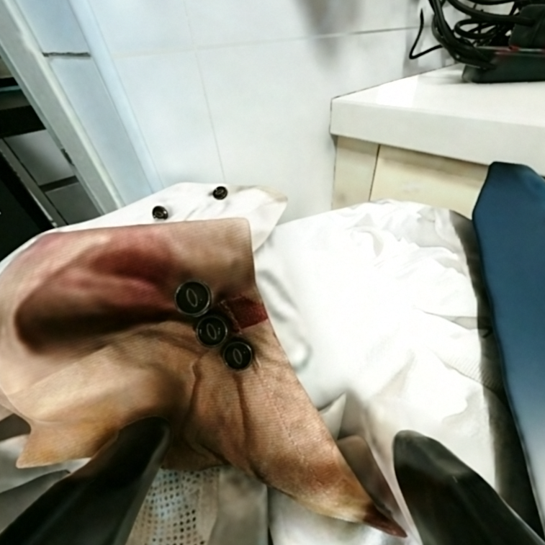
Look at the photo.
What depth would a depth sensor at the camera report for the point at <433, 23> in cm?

39.1 centimeters

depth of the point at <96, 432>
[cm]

9.2 centimeters

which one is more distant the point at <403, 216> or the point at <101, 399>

the point at <403, 216>

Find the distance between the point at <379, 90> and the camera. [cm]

36.5 centimeters

